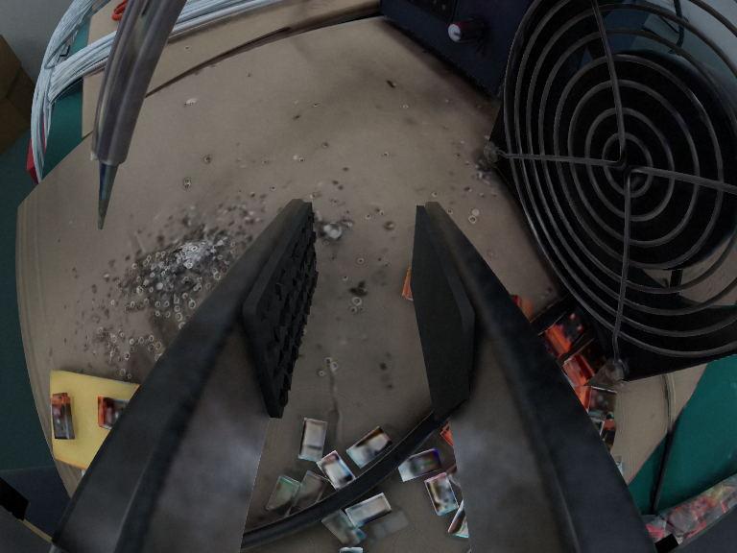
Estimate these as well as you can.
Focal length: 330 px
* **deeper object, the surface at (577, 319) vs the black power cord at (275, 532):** the surface at (577, 319)
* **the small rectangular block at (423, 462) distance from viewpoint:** 0.09 m
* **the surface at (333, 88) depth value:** 0.15 m
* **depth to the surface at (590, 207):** 0.09 m
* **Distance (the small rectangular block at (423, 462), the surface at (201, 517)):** 0.09 m
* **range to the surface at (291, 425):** 0.10 m
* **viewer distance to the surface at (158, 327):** 0.11 m
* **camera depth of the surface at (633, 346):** 0.09 m
